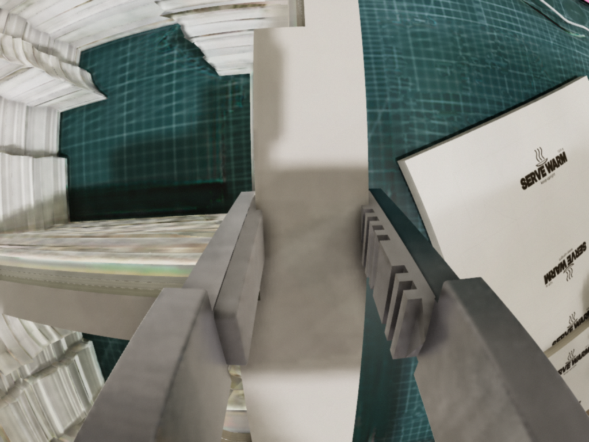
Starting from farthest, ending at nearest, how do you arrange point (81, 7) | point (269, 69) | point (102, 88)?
point (102, 88) > point (81, 7) > point (269, 69)

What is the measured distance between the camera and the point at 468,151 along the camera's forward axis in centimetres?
21.7

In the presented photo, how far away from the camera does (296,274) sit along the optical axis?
68 millimetres

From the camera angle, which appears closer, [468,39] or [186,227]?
[186,227]

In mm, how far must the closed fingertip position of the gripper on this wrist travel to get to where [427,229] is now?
189

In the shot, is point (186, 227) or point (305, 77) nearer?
point (305, 77)

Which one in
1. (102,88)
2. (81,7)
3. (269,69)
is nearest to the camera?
(269,69)

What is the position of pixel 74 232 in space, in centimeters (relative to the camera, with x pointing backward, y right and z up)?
(-15.0, -13.2, -0.7)

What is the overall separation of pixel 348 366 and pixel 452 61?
269 millimetres

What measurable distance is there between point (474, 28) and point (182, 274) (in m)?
0.320

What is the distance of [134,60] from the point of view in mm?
229

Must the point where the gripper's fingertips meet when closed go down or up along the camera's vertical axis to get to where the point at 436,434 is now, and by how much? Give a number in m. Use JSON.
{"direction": "down", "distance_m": 0.030}

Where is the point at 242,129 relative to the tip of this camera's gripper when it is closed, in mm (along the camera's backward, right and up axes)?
(-157, -46, 71)

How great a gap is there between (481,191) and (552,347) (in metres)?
0.210

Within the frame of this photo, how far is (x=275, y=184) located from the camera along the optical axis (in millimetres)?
65

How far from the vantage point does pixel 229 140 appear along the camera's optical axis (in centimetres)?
23.6

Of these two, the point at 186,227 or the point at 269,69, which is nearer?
the point at 269,69

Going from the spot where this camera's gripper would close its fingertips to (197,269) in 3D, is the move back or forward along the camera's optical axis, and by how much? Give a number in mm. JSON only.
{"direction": "back", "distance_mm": 33}

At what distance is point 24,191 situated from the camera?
18.0cm

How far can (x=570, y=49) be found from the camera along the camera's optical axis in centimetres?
21.5

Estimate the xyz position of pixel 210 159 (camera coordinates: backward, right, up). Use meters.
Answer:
(-0.238, -0.068, 0.050)

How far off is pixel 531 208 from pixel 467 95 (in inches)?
4.64

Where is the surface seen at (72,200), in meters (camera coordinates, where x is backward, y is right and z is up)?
(-0.243, -0.217, 0.020)

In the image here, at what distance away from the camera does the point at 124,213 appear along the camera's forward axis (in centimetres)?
24.3

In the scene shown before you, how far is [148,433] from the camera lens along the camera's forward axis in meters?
0.017

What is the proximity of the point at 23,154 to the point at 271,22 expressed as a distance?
0.230m

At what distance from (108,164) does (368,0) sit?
0.916ft
